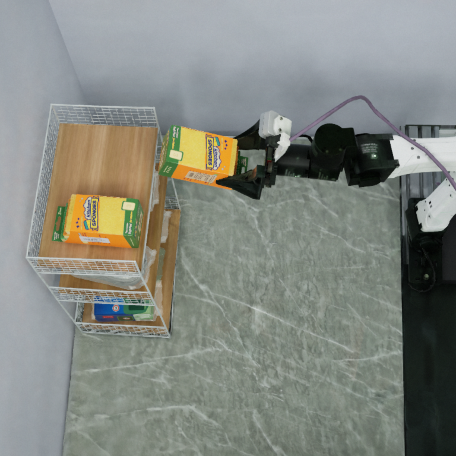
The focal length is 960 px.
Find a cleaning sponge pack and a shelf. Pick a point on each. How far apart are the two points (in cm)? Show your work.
Cleaning sponge pack: pixel (205, 148), depth ≈ 166.3 cm
Shelf: pixel (123, 158), depth ≈ 179.5 cm
Difference across the image ≈ 15.5 cm
Depth difference = 179.5 - 166.3 = 13.2 cm
Distance = √(difference across the image² + depth difference²) = √(15.5² + 13.2²) = 20.4 cm
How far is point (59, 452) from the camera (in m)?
2.010
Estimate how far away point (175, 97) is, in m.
2.174
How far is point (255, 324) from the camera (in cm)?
209.0
